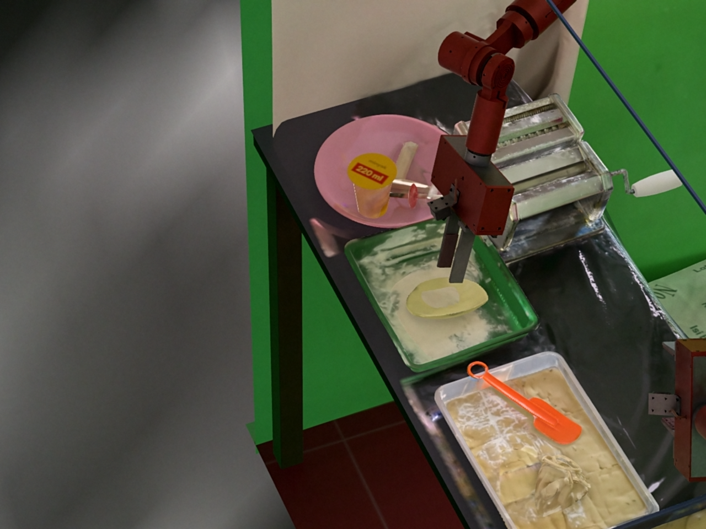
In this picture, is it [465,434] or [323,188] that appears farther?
[323,188]

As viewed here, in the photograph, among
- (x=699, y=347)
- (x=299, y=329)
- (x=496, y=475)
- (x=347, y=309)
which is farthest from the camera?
(x=299, y=329)

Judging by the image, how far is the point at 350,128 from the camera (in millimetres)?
3133

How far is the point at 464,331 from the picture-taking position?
289.6 centimetres

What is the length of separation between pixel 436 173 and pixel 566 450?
438 mm

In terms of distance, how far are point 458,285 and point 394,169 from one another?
20.0 cm

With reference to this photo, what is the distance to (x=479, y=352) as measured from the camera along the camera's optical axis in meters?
2.872

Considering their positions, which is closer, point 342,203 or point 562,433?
point 562,433

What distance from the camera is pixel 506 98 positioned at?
2.755 m

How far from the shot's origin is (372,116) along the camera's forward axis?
10.324ft

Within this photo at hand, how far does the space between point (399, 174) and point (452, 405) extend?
45.5 cm

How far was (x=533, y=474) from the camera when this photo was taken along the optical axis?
2713 mm

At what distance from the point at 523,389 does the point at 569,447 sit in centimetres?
11.5

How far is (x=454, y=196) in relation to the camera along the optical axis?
281.5 centimetres

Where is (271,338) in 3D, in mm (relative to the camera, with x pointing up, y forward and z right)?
(-128, 3534, -143)

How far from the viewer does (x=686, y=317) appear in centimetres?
374.3

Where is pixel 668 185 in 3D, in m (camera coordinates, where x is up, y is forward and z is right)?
(0.120, 3.109, 0.483)
